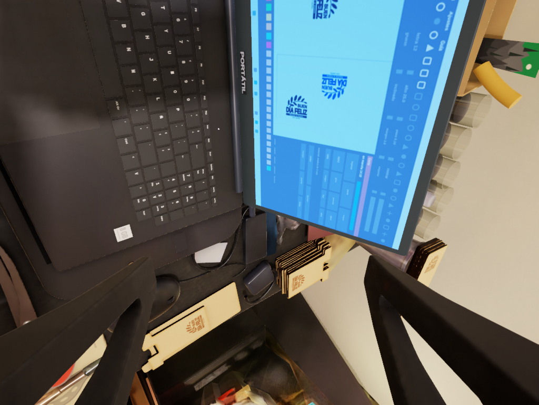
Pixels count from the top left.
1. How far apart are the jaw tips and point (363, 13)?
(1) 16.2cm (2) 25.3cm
2
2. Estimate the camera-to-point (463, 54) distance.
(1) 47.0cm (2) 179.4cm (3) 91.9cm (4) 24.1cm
4
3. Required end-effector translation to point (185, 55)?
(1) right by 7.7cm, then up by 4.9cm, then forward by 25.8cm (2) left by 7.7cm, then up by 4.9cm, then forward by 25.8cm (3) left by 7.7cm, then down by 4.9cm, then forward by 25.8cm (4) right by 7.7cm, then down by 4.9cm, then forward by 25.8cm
2
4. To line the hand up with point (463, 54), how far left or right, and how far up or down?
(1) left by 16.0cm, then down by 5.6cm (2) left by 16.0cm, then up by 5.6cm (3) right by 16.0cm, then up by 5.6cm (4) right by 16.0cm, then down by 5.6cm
3
